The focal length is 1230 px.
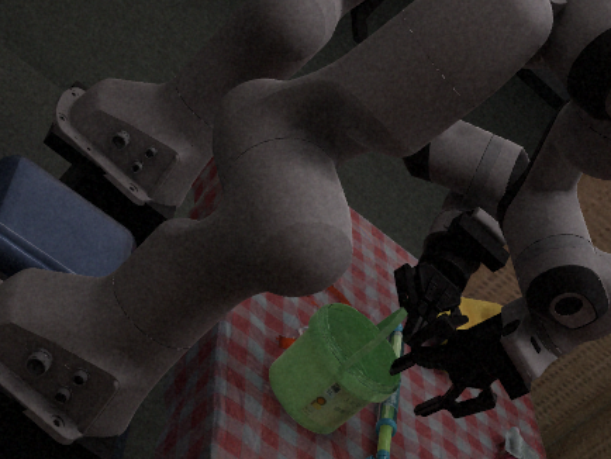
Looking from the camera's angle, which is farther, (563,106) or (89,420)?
(563,106)

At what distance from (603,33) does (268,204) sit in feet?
1.062

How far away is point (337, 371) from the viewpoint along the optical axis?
1.545m

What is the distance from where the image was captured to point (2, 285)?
4.154 ft

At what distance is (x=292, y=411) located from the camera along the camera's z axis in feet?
5.233

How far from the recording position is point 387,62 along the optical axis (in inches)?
42.53

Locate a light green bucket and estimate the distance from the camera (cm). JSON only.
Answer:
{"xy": [323, 379], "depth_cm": 156.8}

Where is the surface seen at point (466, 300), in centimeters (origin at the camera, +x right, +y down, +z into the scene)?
(29.3, 13.0, 223.2)

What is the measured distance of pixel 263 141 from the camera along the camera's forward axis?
114.1cm

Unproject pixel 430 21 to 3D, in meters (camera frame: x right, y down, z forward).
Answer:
(0.107, -0.179, 1.068)

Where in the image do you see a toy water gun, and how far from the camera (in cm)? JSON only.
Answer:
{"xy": [386, 434], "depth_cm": 170.4}

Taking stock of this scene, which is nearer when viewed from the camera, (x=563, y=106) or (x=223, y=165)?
(x=223, y=165)

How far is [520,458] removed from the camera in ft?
6.352

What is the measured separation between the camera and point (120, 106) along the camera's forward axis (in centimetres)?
164.6

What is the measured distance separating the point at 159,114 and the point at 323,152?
1.777 ft

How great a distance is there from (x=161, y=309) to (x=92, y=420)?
14.7 centimetres

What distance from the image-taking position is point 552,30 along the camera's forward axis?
3.617 feet

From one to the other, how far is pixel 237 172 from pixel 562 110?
40.2 cm

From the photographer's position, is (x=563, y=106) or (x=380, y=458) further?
(x=380, y=458)
